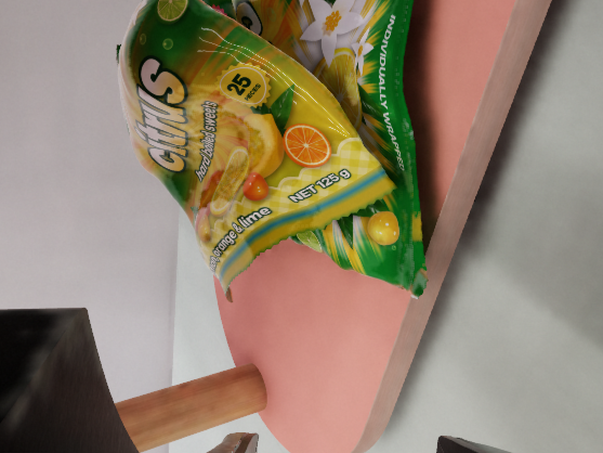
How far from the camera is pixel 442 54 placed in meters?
0.178

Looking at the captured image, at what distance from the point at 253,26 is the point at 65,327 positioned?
0.218 m

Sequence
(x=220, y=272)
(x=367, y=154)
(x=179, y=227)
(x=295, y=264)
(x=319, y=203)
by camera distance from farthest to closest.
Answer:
(x=179, y=227) > (x=295, y=264) > (x=220, y=272) > (x=319, y=203) > (x=367, y=154)

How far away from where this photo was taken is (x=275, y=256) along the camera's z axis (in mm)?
302

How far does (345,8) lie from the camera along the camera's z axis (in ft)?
0.632

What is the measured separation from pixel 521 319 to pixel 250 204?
0.349 feet

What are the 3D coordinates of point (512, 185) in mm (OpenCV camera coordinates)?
(74, -14, 199)

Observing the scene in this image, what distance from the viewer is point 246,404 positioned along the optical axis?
33.3cm

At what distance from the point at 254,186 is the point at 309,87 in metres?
0.045

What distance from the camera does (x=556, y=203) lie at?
0.185 metres

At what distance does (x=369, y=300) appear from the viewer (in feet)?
0.763

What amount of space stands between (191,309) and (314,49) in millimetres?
386

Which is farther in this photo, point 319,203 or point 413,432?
point 413,432

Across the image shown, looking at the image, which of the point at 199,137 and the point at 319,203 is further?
the point at 199,137

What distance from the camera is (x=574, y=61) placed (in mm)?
172

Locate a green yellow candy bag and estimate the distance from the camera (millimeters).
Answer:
[199,116], 218 millimeters

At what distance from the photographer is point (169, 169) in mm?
274

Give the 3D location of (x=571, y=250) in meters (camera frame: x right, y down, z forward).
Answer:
(0.087, 0.008, 0.183)
